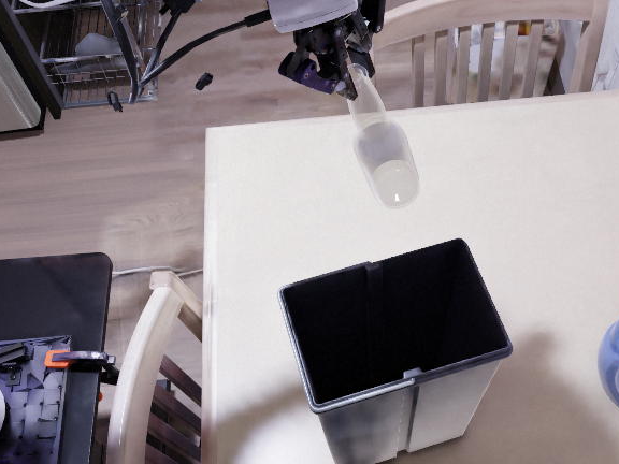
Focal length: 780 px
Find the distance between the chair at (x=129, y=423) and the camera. I'd say 1.07 metres.
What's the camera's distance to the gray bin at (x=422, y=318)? The camera is 1.02 metres from the gray bin at (x=422, y=318).
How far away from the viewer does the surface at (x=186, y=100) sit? The camera is 2.50 metres from the surface at (x=186, y=100).
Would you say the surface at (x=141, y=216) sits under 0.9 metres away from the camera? Nope.
